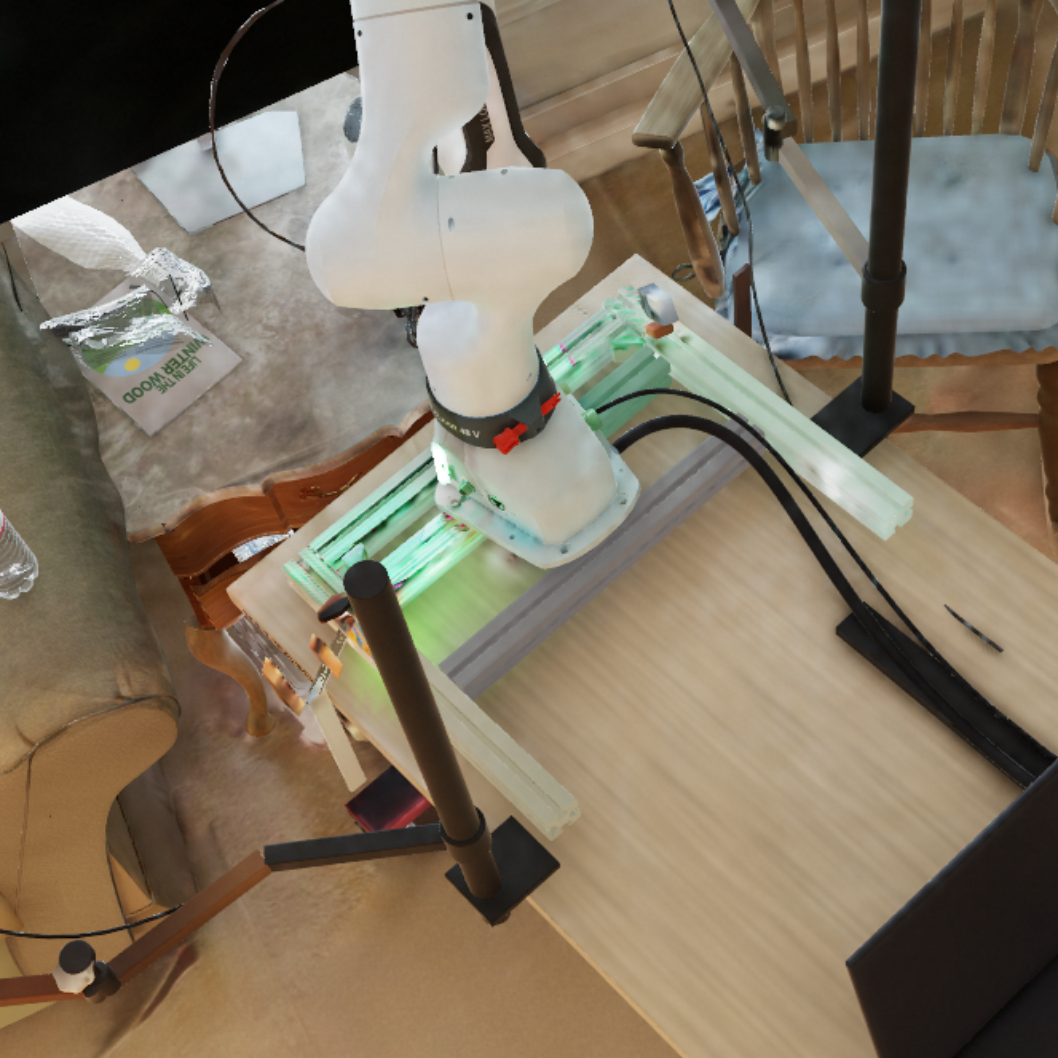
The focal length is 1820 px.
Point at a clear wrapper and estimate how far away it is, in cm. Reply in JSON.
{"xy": [138, 337], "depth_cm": 229.5}
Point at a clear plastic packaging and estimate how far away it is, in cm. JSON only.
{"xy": [171, 283], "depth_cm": 232.4}
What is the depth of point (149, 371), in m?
2.328
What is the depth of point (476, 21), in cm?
154.8
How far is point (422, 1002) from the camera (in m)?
2.442
